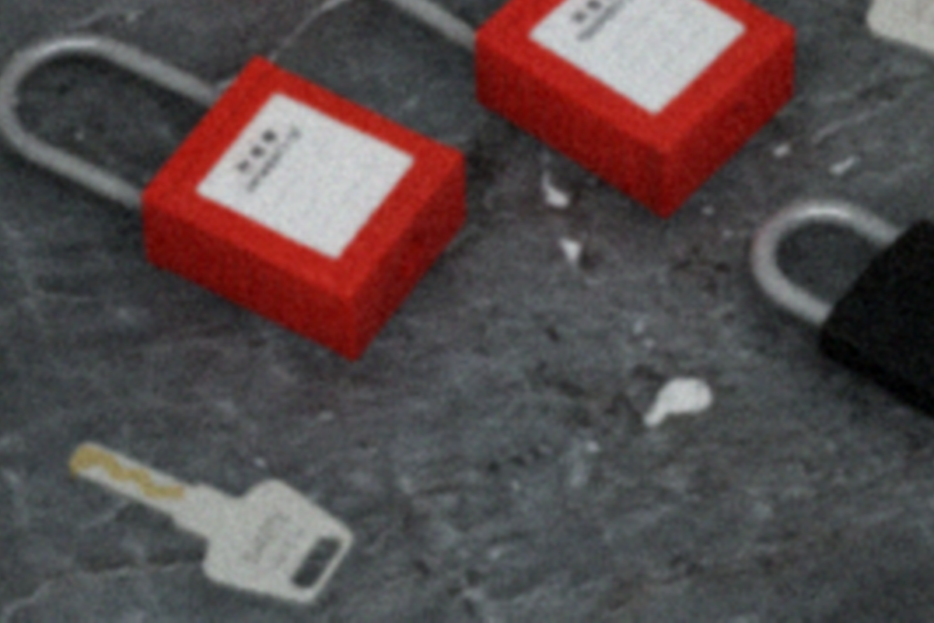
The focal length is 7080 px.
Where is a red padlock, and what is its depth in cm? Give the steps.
Pixel: (330, 173)
Edges: (7, 64), (429, 267)
Span in the image = √((429 - 7)² + (267 - 64)²) = 468 px
Real span ≈ 8.8 cm
Depth = focal length × real span / span in the image = 7080 × 8.8 / 468 = 133.1 cm
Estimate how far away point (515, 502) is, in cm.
123.7
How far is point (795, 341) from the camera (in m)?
1.260
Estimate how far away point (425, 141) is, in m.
1.263
